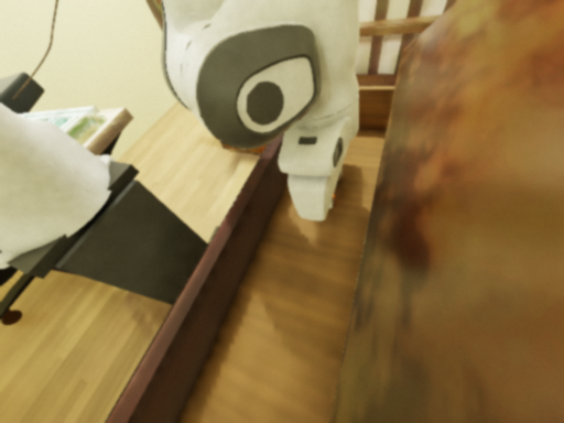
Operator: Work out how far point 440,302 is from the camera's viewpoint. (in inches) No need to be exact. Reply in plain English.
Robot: The camera depth at point 440,302 is 5in.
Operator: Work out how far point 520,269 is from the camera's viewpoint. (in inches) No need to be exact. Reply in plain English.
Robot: The camera depth at point 520,269 is 4in.
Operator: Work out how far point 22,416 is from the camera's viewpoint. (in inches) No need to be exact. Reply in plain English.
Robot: The camera depth at point 22,416 is 36in.
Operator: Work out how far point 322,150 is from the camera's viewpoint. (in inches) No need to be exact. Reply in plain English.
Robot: The camera depth at point 322,150 is 9in.
